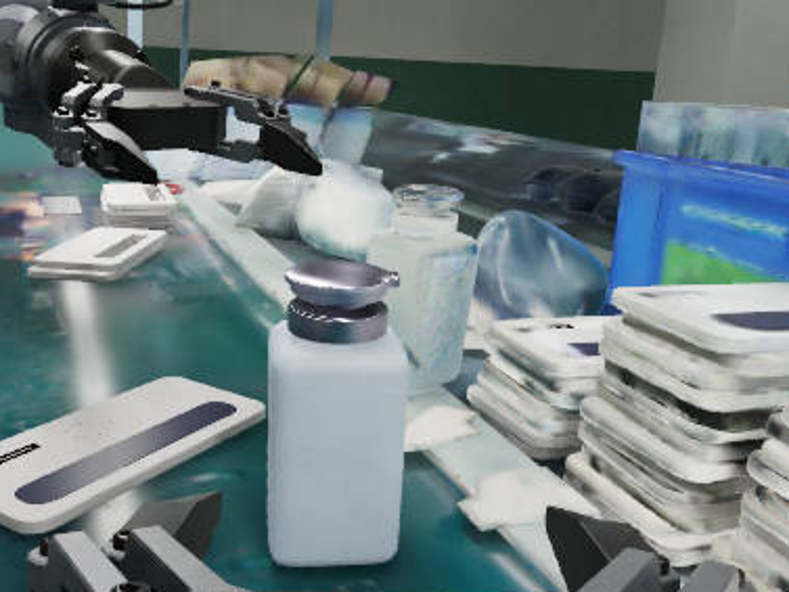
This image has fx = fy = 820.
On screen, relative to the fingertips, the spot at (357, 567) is lower.
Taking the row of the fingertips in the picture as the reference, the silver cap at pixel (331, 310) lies above it.
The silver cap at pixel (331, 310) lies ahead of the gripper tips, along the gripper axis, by 8 cm.
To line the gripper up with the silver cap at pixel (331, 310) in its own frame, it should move 2 cm to the left and 5 cm up.
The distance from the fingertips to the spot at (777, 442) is 16 cm.
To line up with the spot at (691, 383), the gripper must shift right.
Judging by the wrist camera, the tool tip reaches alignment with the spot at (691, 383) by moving up.
